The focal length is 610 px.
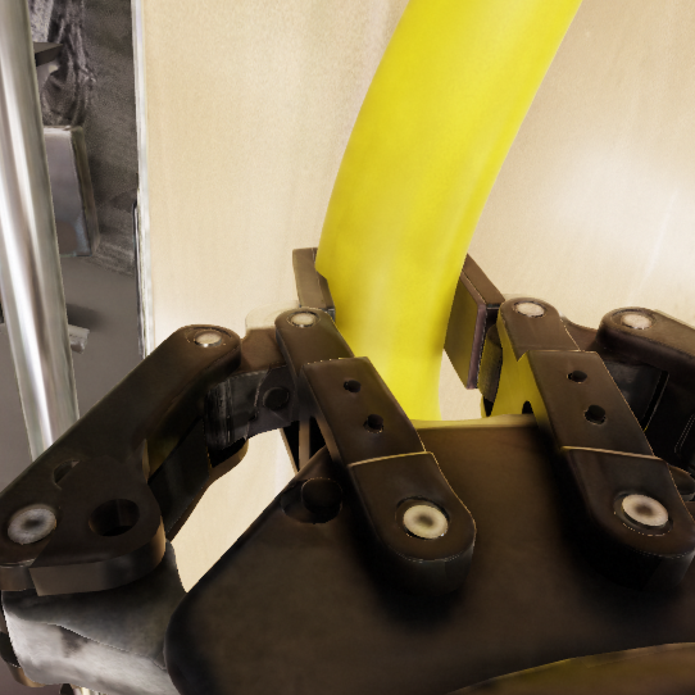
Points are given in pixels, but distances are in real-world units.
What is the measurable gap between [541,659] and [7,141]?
8.80 inches

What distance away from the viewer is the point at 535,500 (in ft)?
0.271

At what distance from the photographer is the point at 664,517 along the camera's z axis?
7.2cm

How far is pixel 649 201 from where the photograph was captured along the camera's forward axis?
0.232 metres

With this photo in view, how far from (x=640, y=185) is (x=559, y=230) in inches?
1.19

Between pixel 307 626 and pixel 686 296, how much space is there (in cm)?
24.2

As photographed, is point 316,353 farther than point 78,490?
Yes

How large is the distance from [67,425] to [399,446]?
23.6 centimetres

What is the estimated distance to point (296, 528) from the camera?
2.98 inches

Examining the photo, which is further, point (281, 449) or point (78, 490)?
point (281, 449)

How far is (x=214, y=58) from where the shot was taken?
7.24 inches

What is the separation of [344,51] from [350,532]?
0.161 m

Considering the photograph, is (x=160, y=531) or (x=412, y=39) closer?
(x=160, y=531)

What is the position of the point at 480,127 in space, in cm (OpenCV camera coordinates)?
(2.5, -4.1, 11.8)

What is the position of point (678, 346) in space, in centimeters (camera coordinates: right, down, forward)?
(5.7, 0.0, 11.2)

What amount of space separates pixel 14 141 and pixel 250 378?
15.8 centimetres

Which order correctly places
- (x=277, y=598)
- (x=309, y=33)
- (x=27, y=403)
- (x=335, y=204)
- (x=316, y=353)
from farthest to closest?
(x=27, y=403)
(x=309, y=33)
(x=335, y=204)
(x=316, y=353)
(x=277, y=598)

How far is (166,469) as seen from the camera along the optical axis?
9.2 cm

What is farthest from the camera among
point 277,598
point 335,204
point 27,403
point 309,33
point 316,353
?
point 27,403

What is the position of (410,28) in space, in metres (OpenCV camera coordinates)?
(0.012, -0.060, 0.118)

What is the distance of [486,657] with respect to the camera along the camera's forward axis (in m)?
0.063

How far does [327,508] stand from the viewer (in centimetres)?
7.9

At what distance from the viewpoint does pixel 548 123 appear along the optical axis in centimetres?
21.1
